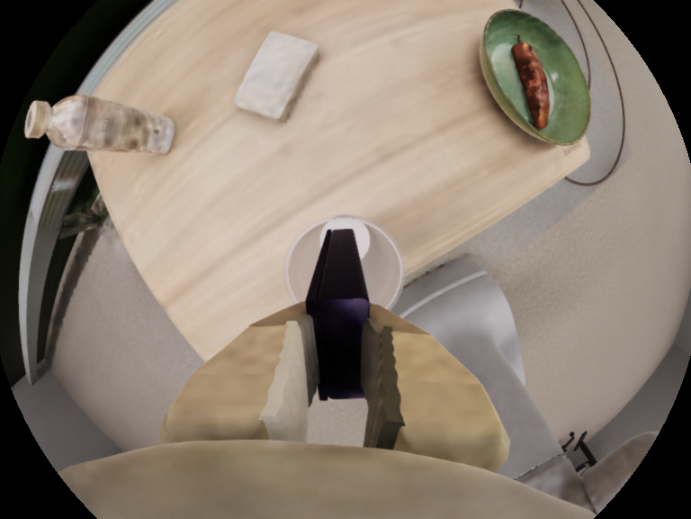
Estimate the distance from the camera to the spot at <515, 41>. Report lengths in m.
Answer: 0.197m
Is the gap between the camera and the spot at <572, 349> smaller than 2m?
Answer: yes
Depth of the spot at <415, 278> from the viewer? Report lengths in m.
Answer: 0.806m
